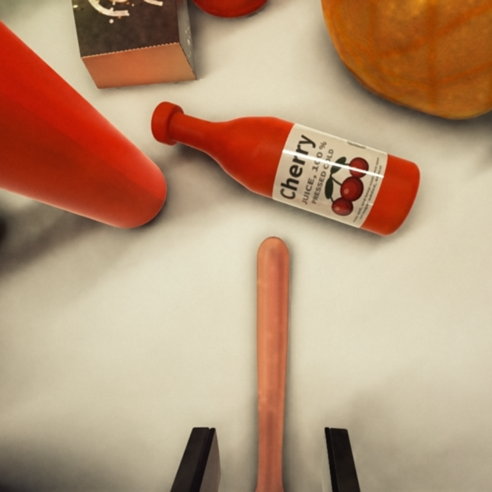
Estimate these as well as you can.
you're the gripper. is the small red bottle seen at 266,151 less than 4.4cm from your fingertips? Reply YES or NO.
NO
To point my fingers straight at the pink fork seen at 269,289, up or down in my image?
up
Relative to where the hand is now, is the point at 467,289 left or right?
right
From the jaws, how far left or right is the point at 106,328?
left by 7.4cm
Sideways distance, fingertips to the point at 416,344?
right by 6.3cm
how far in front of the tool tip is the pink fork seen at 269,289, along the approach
approx. 4.6cm
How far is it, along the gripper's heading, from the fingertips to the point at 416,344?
approx. 4.2cm
